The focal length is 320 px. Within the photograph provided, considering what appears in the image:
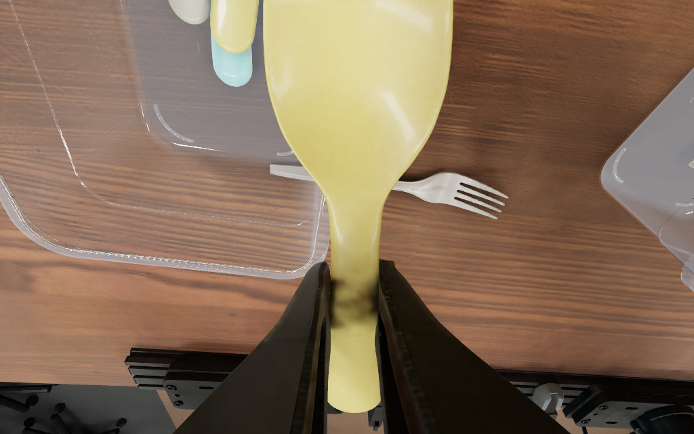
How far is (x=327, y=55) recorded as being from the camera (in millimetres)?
61

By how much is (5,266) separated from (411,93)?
0.393m

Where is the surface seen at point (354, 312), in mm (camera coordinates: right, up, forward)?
(2, -27, 89)

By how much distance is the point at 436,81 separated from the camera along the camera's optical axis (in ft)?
0.195

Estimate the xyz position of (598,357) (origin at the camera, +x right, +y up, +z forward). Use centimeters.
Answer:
(30.1, -16.8, 38.4)

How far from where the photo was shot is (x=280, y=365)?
4.9 centimetres

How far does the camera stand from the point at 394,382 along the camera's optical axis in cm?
7.8

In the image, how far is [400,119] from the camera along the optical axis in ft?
0.214

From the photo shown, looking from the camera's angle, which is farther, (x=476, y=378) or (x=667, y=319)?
(x=667, y=319)

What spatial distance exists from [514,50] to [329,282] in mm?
181

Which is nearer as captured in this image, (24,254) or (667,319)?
(24,254)

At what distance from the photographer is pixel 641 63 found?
0.628 feet

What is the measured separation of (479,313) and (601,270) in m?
0.116

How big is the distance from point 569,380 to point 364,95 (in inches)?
19.16

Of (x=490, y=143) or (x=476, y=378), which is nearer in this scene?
(x=476, y=378)

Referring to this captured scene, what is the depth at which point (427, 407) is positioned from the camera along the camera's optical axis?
0.132 ft

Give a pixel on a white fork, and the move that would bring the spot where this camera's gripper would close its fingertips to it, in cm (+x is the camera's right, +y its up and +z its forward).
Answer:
[427,188], offset (5.6, 3.8, 13.5)

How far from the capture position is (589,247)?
0.915ft
